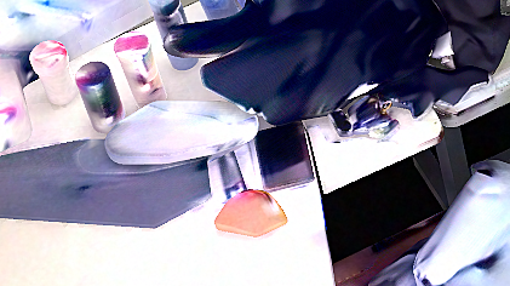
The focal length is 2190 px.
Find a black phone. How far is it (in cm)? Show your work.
Position in the image: (290, 165)
Edges: (258, 162), (308, 151)
Apparent size = √((308 − 258)² + (162 − 151)²) = 51 px
Real size ≈ 9.9 cm
Distance = focal length × real size / apparent size = 2190 × 9.9 / 51 = 425.1 cm
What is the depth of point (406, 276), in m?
4.208
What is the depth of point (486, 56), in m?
4.294
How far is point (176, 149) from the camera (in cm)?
422.0
